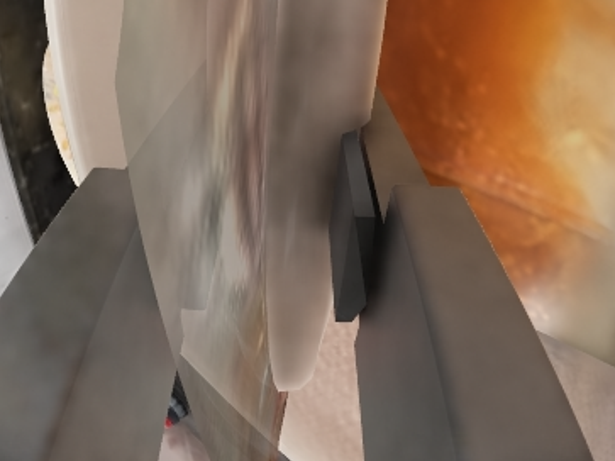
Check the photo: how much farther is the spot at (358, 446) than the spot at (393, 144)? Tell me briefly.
Something like 0.109 metres.
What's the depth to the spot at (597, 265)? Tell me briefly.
Approximately 0.166 metres.
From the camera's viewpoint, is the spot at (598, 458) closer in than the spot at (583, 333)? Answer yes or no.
Yes
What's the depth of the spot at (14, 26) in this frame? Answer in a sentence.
It's 0.311 metres away.
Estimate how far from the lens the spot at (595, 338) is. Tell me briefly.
Approximately 0.181 metres.
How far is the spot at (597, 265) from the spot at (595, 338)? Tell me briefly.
0.041 metres
